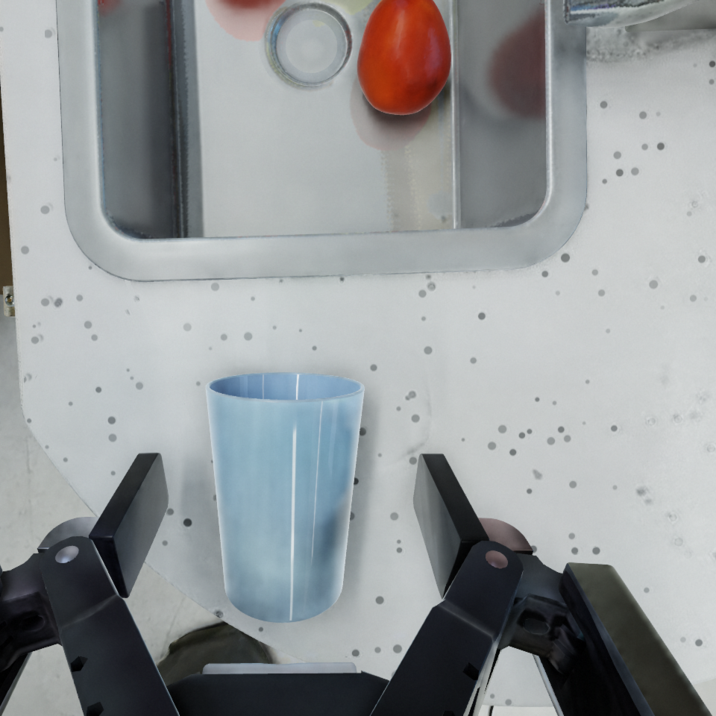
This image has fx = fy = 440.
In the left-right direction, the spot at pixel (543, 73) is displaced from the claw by nine centimetres to the right.
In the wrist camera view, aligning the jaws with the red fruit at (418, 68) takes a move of five centimetres to the right and thirteen centimetres up.
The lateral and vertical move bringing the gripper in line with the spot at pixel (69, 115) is eight centimetres to the left and eleven centimetres up.
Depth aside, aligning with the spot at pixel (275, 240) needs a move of one centimetre to the left and seven centimetres up.
